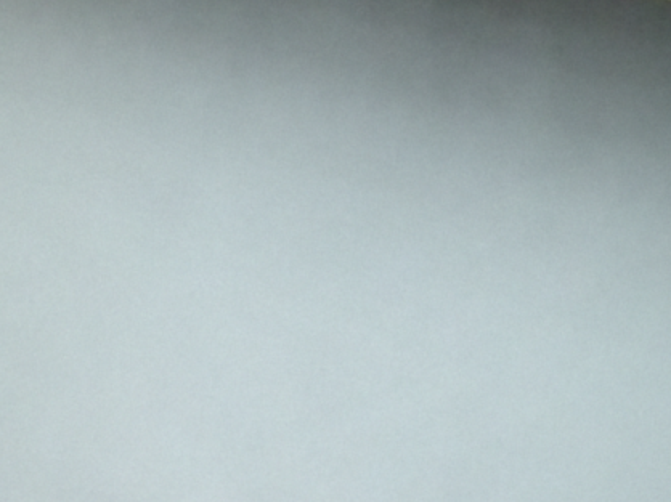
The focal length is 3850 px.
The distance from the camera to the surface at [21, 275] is 56.9 cm.
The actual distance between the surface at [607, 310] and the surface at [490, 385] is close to 2.3 cm.
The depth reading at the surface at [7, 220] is 56.7 cm.
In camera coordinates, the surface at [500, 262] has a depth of 52.1 cm.
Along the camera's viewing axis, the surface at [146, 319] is 55.9 cm out.
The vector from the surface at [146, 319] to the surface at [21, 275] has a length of 2.3 cm.
